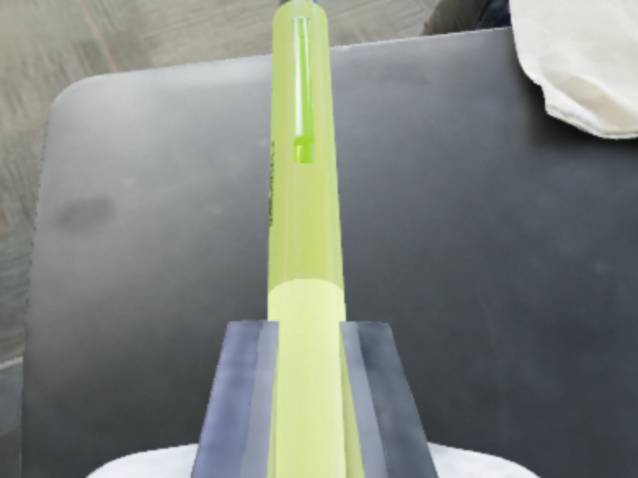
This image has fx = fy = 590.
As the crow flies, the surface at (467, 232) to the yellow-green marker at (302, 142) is 0.157 m.
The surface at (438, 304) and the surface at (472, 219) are 0.043 m apart.
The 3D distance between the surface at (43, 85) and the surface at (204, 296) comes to 1.156 m.
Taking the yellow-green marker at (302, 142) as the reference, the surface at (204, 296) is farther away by 0.123 m.
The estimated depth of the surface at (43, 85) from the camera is 1.198 m.
